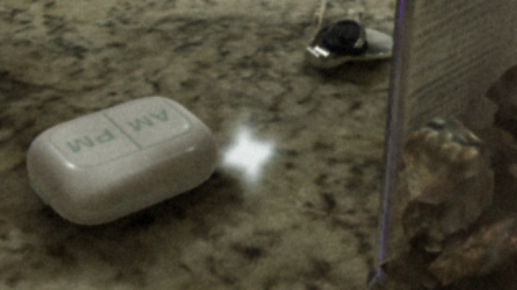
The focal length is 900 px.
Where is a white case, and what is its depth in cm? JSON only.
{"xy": [155, 131], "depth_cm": 30.0}
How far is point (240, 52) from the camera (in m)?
0.40
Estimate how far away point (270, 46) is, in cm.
40.3
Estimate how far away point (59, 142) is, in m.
0.29
